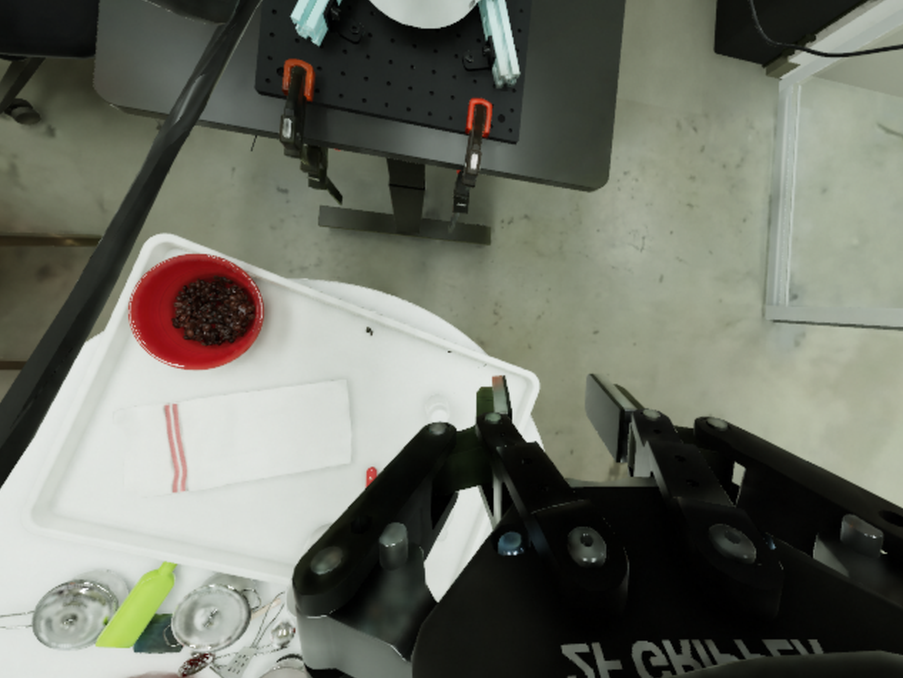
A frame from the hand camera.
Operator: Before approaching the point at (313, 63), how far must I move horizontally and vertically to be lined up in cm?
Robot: left: 21.8 centimetres / up: 27.2 centimetres
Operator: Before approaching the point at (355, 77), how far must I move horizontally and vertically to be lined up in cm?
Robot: left: 17.3 centimetres / up: 26.1 centimetres
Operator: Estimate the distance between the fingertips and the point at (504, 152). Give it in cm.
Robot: 36.7 centimetres
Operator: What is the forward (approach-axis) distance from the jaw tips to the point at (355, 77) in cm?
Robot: 28.3 centimetres
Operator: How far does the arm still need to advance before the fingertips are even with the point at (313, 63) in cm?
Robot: 27.6 centimetres
